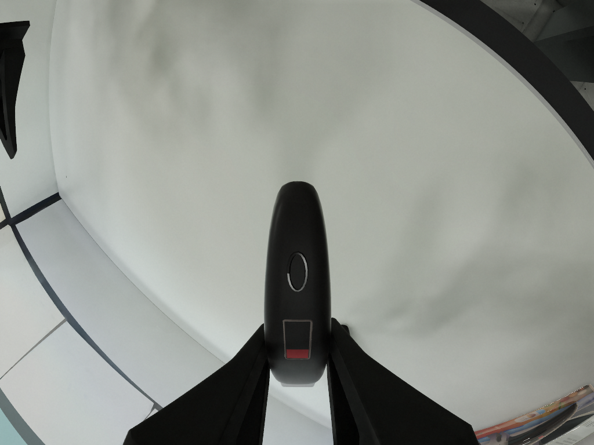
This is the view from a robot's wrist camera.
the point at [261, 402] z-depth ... 8.5 centimeters
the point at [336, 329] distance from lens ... 9.2 centimeters
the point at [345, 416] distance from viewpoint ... 7.8 centimeters
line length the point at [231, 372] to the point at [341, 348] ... 3.3 centimeters
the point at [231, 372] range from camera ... 6.6 centimeters
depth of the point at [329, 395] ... 9.0 centimeters
